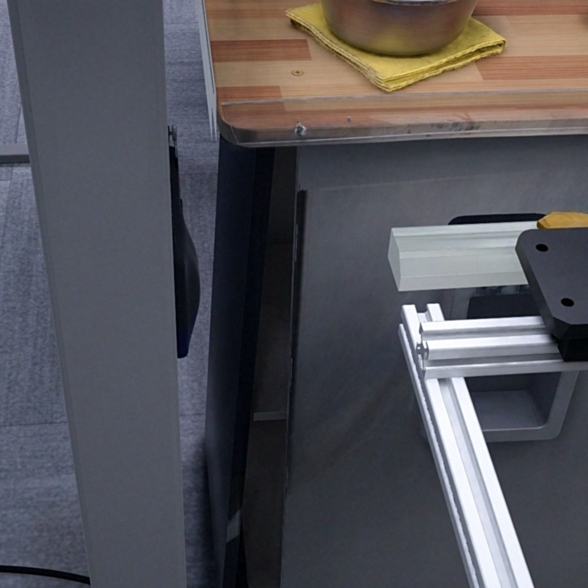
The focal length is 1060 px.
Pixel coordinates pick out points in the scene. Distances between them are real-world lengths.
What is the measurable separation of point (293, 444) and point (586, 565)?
1.157 feet

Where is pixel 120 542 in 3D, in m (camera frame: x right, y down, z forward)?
(-0.076, 0.109, 0.468)

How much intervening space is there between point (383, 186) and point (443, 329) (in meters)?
0.22

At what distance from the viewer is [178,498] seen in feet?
1.49

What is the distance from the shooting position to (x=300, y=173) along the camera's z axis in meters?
0.69

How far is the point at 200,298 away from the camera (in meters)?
1.43

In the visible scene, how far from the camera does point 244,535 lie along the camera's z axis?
1.11 metres

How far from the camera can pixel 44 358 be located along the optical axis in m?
1.33

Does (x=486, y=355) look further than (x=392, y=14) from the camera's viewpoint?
No

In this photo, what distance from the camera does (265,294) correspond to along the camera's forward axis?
3.324ft

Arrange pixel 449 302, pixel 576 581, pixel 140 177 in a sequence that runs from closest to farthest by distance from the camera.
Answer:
1. pixel 140 177
2. pixel 449 302
3. pixel 576 581

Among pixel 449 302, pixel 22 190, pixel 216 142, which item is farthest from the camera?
pixel 216 142

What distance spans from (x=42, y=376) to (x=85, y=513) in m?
0.88

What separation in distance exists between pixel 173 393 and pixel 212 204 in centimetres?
119.1

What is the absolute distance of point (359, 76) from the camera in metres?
0.69

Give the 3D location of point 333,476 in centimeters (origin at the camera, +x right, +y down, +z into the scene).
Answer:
(3.3, 15.5, 90.0)

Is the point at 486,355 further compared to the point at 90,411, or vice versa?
the point at 486,355

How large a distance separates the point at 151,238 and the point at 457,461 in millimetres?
189

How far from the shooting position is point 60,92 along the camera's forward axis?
0.32 meters

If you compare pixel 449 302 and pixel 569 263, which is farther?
pixel 449 302

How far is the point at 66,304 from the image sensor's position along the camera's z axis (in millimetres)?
374

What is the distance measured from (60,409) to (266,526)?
0.31 m

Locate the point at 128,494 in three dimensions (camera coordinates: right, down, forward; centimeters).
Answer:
(-7.0, 8.4, 44.7)
